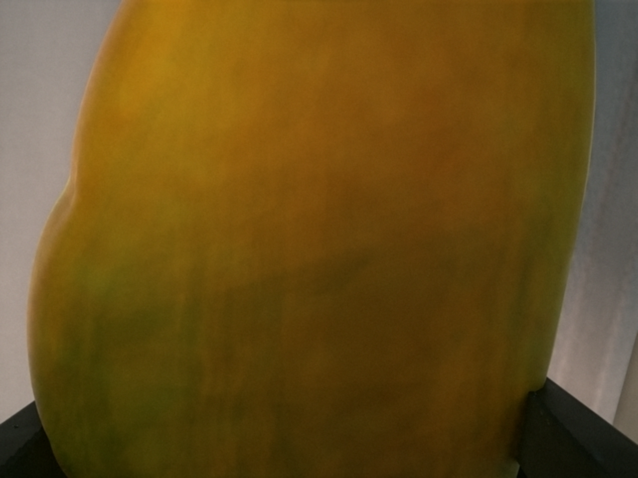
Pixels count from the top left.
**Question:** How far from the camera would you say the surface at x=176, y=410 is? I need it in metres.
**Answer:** The depth is 0.054 meters.

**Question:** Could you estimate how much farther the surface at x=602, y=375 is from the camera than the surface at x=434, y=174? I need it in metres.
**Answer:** 0.084 meters farther.

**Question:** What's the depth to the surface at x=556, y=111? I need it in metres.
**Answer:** I'd estimate 0.058 meters.

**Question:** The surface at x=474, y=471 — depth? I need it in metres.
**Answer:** About 0.068 meters from the camera.

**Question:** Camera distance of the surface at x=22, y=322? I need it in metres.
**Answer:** Estimated at 0.129 meters.

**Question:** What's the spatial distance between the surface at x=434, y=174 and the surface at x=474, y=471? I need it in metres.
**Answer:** That's roughly 0.038 meters.

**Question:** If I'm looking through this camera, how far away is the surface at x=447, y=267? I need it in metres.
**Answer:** Maybe 0.058 meters.

